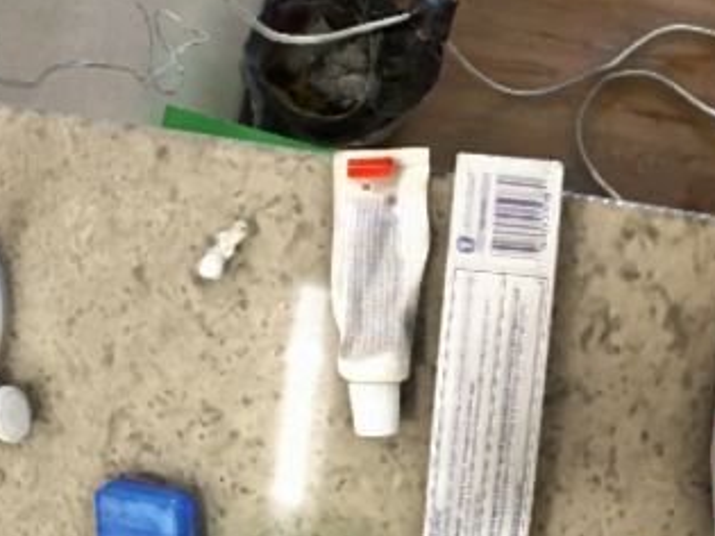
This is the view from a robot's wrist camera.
Query: ok so point (205, 298) and the long toothpaste box at (486, 205), which one is further away from the camera in this shot
a. the long toothpaste box at (486, 205)
b. point (205, 298)
Result: b. point (205, 298)
Query: From this vantage point, how far off is point (287, 214)?
a. 14.8 cm
b. 27.2 cm
Result: b. 27.2 cm
Query: What depth does the camera see point (107, 287) at?
a. 28.8 cm
b. 16.7 cm
Result: a. 28.8 cm
Query: Checking: how far is point (205, 298) from the long toothpaste box at (486, 205)?
a. 5.5 cm
b. 11.5 cm
Result: b. 11.5 cm
Query: What's the camera's distance to point (121, 507)?
a. 13.7 cm
b. 27.1 cm
Result: b. 27.1 cm
Query: Looking at this photo, what's the depth of point (305, 518)?
a. 47.6 cm
b. 15.8 cm
c. 27.4 cm
d. 9.1 cm
Result: c. 27.4 cm
Query: Determine the distance from point (305, 518) to point (312, 412).
a. 4.3 cm
b. 9.0 cm
Result: a. 4.3 cm
